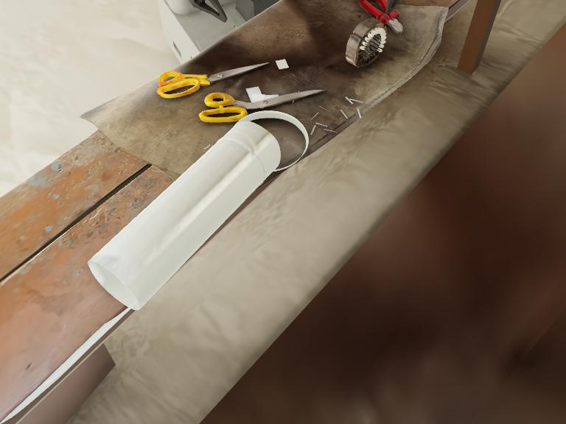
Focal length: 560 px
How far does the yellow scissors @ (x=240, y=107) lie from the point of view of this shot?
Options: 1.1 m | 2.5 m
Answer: 1.1 m
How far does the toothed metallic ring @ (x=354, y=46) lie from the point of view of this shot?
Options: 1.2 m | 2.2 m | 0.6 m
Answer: 1.2 m
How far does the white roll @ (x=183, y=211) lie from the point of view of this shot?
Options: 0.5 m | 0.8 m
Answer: 0.8 m
